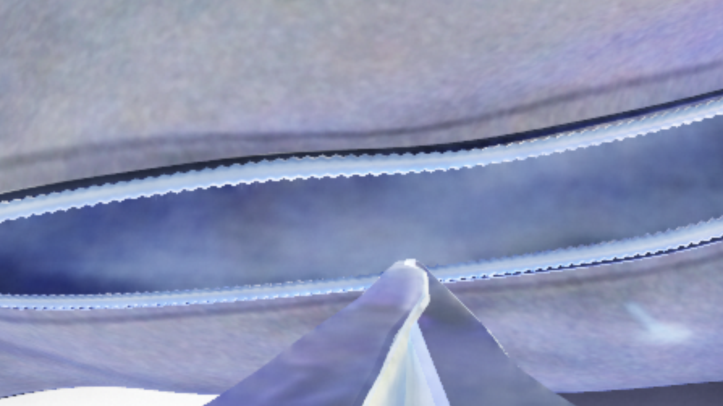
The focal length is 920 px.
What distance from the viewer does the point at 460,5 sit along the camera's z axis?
12.9 centimetres

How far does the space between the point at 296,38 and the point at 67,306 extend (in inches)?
2.87

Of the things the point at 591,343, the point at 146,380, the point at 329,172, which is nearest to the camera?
the point at 329,172

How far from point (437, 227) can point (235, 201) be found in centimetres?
4.5

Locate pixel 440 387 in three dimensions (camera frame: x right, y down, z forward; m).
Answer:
(0.007, 0.017, 0.084)

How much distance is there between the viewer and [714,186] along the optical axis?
0.207m

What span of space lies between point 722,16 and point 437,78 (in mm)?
42

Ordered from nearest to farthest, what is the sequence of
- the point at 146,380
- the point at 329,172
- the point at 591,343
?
1. the point at 329,172
2. the point at 591,343
3. the point at 146,380

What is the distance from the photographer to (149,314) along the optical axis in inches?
6.75

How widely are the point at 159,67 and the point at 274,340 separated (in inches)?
2.35

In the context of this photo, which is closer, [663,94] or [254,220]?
[663,94]

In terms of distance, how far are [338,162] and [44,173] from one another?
4.4cm

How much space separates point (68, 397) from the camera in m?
0.233

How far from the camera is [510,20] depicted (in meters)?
0.129

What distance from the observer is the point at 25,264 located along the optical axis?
8.33 inches

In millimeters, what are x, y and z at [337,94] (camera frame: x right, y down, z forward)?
(-3, -15, 130)

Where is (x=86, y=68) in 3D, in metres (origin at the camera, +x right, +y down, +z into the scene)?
(-0.040, -0.020, 0.138)

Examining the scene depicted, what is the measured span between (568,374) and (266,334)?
0.183 ft

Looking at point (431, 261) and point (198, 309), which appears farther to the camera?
point (431, 261)

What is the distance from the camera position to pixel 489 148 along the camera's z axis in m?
0.131

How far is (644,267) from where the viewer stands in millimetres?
152

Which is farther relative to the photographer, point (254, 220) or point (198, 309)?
point (254, 220)

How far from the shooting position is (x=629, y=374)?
166 mm
